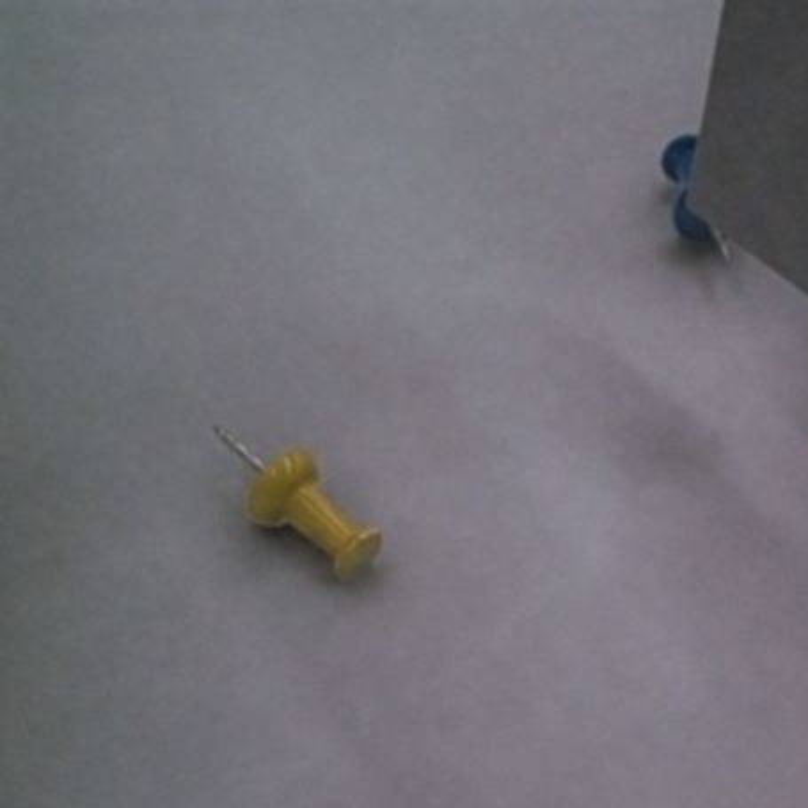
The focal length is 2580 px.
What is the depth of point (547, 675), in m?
0.256
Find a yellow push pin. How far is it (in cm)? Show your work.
Position in the image: (277, 492)
Edges: (228, 433), (363, 569)
Size in the image = √((363 - 228)² + (569 - 433)²) = 192 px
True size ≈ 2.0 cm
Distance = focal length · true size / size in the image = 2580 · 2.0 / 192 = 26.9 cm
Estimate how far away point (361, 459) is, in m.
0.274
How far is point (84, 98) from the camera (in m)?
0.311
